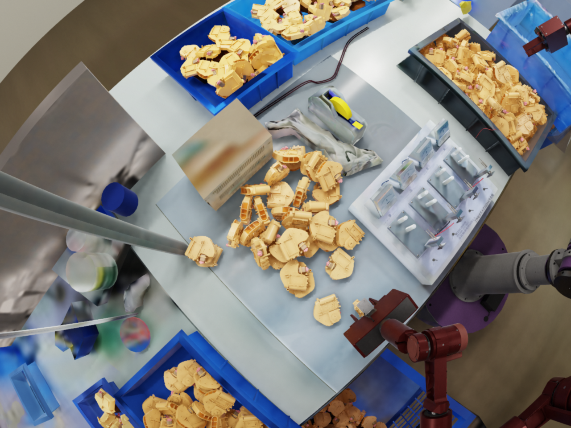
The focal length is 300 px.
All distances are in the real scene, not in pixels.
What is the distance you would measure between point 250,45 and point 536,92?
3.650 ft

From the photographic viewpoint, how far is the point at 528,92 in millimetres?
771

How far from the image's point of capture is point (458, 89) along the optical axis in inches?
31.07

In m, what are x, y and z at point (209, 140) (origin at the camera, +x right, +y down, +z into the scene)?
(-0.199, -0.193, 0.746)

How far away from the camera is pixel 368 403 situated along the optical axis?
1218 millimetres

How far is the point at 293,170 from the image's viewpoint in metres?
0.866

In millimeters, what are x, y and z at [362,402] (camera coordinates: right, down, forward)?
(377, 931, 1221)

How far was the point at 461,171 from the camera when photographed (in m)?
0.784

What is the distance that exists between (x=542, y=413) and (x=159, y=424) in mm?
977

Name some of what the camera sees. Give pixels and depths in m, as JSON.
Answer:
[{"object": "gray plastic bin", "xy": [413, 65], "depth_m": 0.885}, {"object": "test fixture", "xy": [395, 207], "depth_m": 0.774}, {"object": "tan box", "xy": [233, 150], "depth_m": 0.736}, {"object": "loose gearbox", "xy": [272, 231], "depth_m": 0.759}, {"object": "gray cloth", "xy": [326, 144], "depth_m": 0.825}]

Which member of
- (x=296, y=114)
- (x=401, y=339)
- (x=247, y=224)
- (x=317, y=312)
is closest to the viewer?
(x=401, y=339)

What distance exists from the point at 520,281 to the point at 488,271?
18.3cm

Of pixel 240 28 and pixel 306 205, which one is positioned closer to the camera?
pixel 306 205

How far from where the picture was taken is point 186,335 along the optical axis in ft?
2.347

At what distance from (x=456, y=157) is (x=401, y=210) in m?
0.265

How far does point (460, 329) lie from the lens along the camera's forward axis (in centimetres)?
42.5

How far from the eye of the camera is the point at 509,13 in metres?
0.739

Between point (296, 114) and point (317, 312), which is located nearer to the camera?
point (317, 312)
